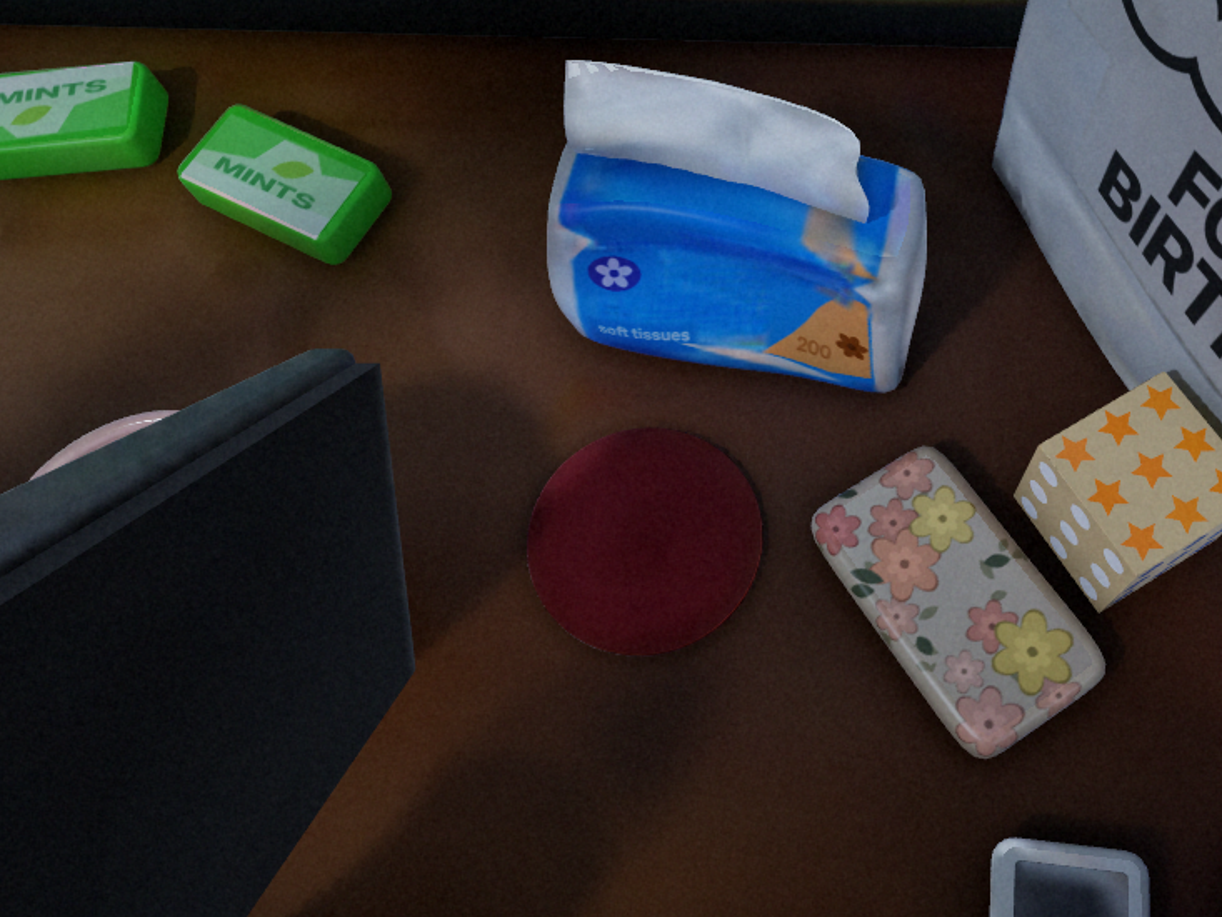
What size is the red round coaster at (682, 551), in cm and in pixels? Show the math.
Physical span ≈ 9.2 cm
Edge pixels: (526, 541), (763, 541)
Apparent span = 763 - 526 = 237 px
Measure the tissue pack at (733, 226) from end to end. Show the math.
Physical span ≈ 13.7 cm
Edge pixels: (550, 196), (926, 258)
Apparent span = sqrt((926 - 550)^2 + (258 - 196)^2) = 381 px
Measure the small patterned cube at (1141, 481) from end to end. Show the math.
Physical span ≈ 7.3 cm
Edge pixels: (1050, 548), (1213, 429)
Apparent span = sqrt((1213 - 1050)^2 + (548 - 429)^2) = 202 px
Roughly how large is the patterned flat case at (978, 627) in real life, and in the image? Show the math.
Physical span ≈ 10.7 cm
Edge pixels: (870, 476), (1046, 721)
Apparent span = sqrt((1046 - 870)^2 + (721 - 476)^2) = 302 px
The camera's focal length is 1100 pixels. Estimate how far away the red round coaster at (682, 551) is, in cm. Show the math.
Depth = focal length * physical span / apparent span = 1100 * 9.2 / 237 = 42.7 cm
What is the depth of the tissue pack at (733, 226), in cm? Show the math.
Depth = focal length * physical span / apparent span = 1100 * 13.7 / 381 = 39.6 cm
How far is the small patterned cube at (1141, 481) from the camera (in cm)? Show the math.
Depth = focal length * physical span / apparent span = 1100 * 7.3 / 202 = 39.8 cm
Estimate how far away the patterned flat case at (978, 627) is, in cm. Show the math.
Depth = focal length * physical span / apparent span = 1100 * 10.7 / 302 = 39.0 cm
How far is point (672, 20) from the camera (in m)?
0.510
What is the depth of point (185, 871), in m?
0.062
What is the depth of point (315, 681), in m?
0.078
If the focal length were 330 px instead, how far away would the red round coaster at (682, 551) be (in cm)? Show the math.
Depth = focal length * physical span / apparent span = 330 * 9.2 / 237 = 12.8 cm
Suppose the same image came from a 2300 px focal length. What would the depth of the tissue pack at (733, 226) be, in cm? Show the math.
Depth = focal length * physical span / apparent span = 2300 * 13.7 / 381 = 82.7 cm
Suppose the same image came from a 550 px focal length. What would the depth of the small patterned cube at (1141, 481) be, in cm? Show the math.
Depth = focal length * physical span / apparent span = 550 * 7.3 / 202 = 19.9 cm
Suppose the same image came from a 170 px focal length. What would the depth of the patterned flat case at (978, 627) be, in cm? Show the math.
Depth = focal length * physical span / apparent span = 170 * 10.7 / 302 = 6.0 cm
